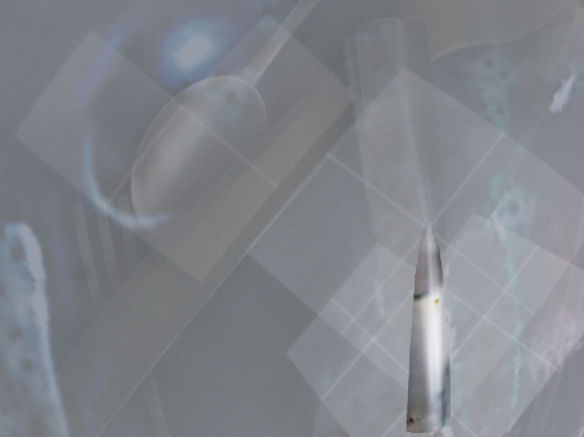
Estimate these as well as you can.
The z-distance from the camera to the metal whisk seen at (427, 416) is 0.097 m.
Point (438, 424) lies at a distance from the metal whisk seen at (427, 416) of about 0.005 m.
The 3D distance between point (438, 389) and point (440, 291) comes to 0.027 m.
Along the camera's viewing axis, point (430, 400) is 0.096 m out.
